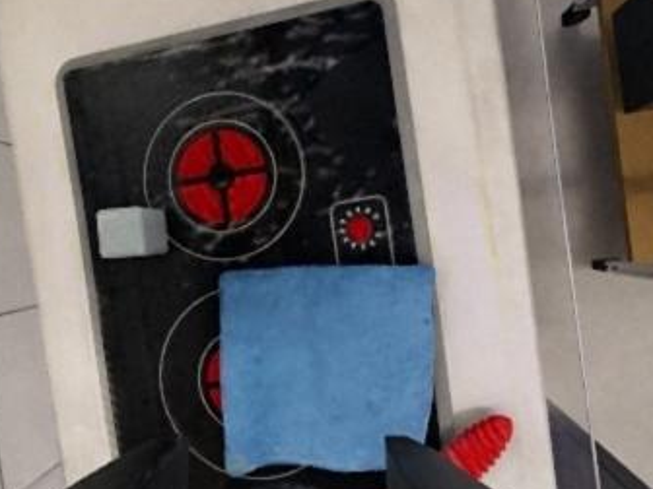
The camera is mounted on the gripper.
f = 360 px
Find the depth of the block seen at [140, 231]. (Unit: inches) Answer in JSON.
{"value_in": 6.8}
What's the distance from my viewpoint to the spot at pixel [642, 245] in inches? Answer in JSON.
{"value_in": 23.1}
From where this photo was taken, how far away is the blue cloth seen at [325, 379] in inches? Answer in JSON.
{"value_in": 7.2}
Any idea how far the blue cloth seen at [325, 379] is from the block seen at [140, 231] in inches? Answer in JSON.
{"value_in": 4.7}
